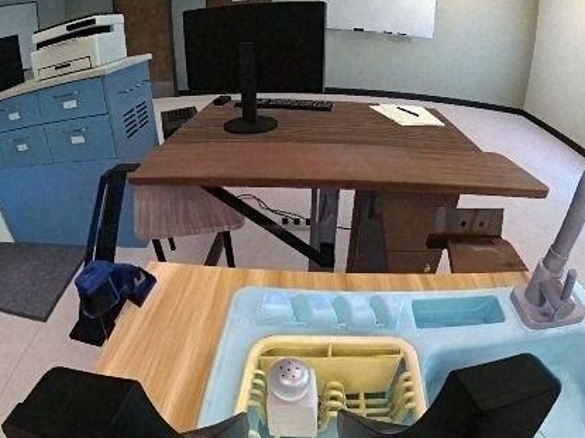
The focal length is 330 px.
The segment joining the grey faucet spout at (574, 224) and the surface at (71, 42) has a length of 164.5cm.
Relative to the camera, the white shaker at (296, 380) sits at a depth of 17.4cm.
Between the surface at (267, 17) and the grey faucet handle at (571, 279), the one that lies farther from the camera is the surface at (267, 17).
